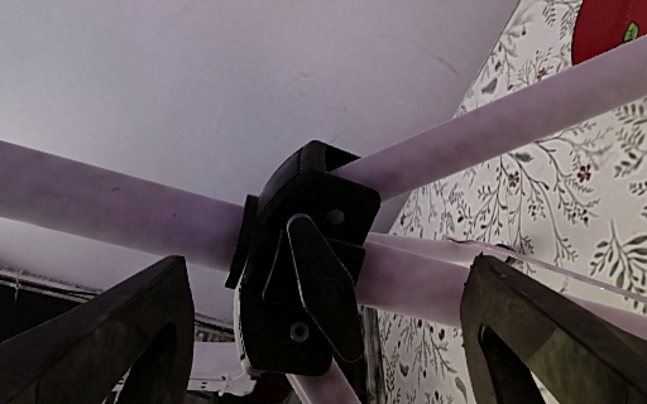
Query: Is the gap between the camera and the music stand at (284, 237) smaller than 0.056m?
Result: no
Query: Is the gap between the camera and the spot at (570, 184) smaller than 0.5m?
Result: yes
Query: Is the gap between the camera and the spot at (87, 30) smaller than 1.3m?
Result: yes
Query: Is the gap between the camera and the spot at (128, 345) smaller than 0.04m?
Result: no
